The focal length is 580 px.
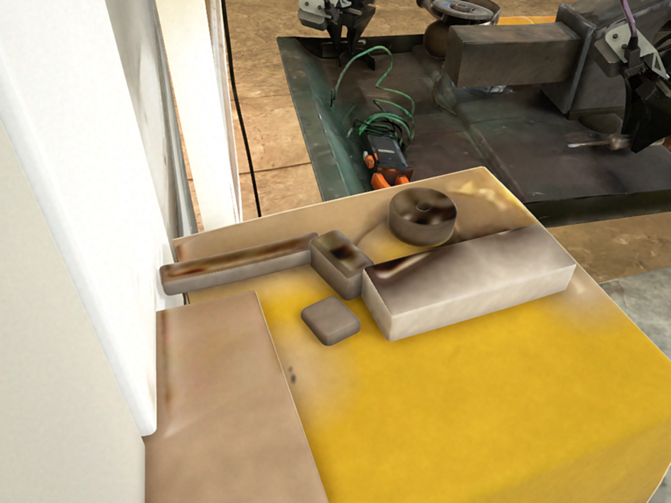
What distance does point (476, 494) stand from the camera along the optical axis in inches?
9.07

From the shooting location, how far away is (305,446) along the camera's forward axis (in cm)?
23.1

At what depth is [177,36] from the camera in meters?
0.273

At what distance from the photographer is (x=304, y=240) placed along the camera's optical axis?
0.310 meters

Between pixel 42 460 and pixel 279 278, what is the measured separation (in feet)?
0.620

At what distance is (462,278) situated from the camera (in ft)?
0.931

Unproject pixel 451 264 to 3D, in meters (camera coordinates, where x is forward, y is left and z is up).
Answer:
(0.290, -0.058, -0.006)

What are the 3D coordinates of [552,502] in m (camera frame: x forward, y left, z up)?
(0.262, -0.098, -0.113)

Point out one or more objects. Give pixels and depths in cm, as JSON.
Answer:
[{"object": "small dark roller", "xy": [436, 224], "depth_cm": 32.0}]

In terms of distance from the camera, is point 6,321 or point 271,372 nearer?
point 6,321

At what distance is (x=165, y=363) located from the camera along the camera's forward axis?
0.838 feet

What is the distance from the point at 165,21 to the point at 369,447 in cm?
21.0

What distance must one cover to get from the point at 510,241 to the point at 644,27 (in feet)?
2.089

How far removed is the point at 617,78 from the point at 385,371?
737mm

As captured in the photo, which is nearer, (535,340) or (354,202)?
(535,340)

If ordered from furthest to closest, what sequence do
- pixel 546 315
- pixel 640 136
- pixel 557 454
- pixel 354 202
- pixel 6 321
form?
pixel 640 136 → pixel 354 202 → pixel 546 315 → pixel 557 454 → pixel 6 321

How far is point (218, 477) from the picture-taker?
0.724 feet

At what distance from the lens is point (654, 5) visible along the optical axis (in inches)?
29.54
